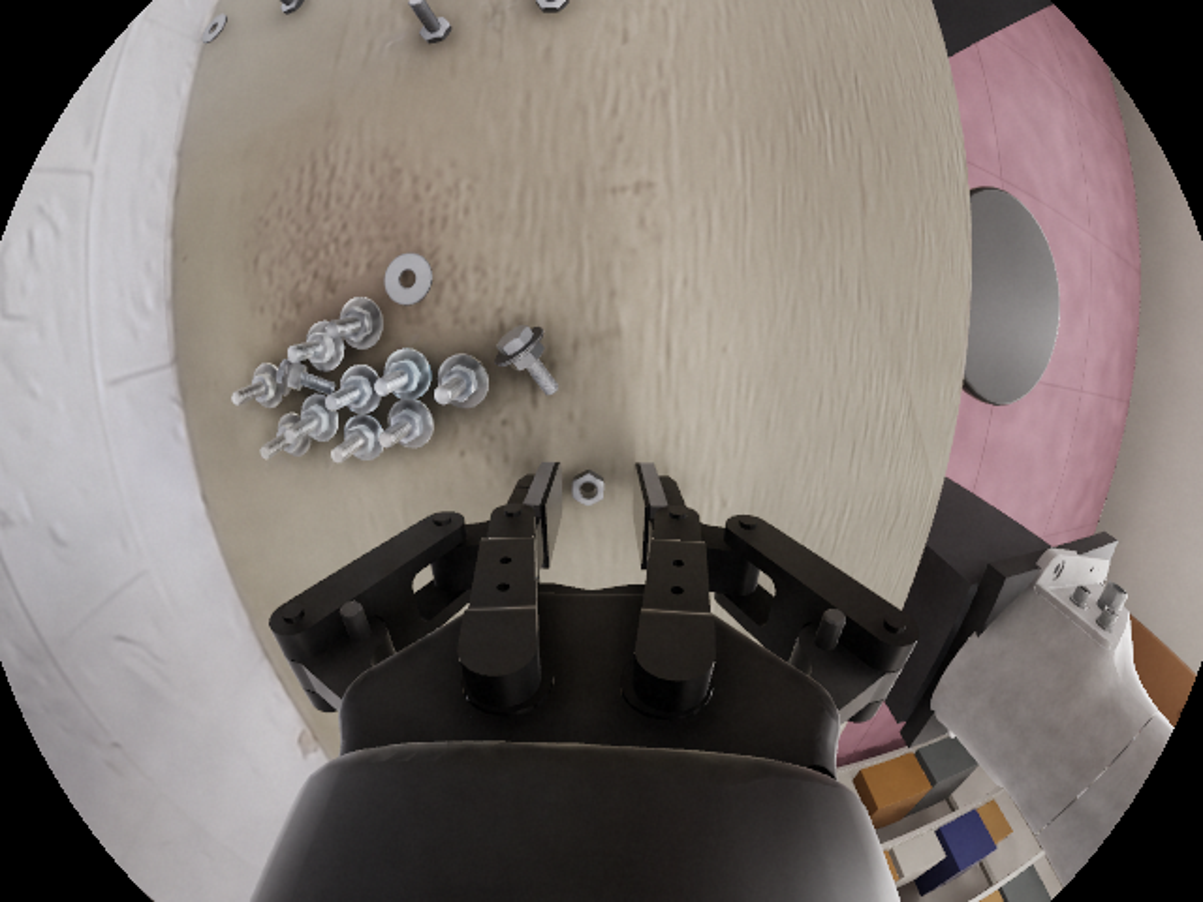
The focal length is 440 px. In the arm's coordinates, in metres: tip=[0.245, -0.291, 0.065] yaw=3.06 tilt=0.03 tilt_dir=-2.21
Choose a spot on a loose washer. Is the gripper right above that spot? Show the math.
Loose washer: pixel (395, 265)
Where the gripper would land: (597, 480)
Error right in the image ≈ -0.077 m
Error up in the image ≈ 0.084 m
Image right, in the arm's axes = (cos(yaw), sin(yaw)) = (cos(3.06), sin(3.06)) = (-0.997, 0.082)
Image up, in the arm's axes = (-sin(yaw), cos(yaw)) = (-0.082, -0.997)
Move = error right * image right + error up * image up = -0.077 * (-0.997, 0.082) + 0.084 * (-0.082, -0.997) = (0.070, -0.090) m
Target = tip + move = (0.245, -0.291) + (0.070, -0.090) = (0.315, -0.381) m
Distance to move = sqrt(0.070^2 + (-0.090)^2) = 0.114 m
Lined up (within 0.02 m)? 0.114 >= 0.02, so no
